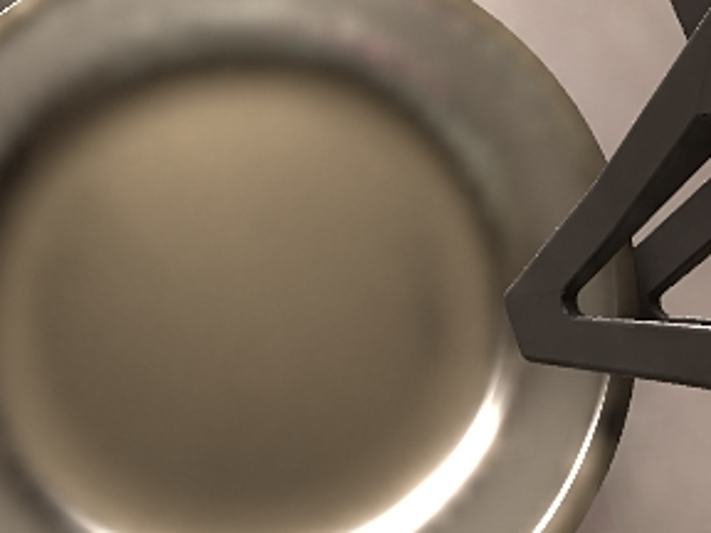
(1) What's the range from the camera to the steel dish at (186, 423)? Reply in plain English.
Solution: Along the camera's viewing axis, the steel dish at (186, 423) is 0.198 metres out.
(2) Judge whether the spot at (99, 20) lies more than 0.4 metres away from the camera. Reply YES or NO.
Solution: NO
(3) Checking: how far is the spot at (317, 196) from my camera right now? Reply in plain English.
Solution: The range from the camera to the spot at (317, 196) is 0.219 metres.
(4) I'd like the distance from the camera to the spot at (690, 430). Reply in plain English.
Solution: The picture puts the spot at (690, 430) at a depth of 0.222 metres.
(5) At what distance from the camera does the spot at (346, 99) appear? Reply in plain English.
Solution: The distance between the lens and the spot at (346, 99) is 0.228 metres.
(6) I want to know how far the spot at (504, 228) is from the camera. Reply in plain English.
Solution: The camera is separated from the spot at (504, 228) by 0.215 metres.
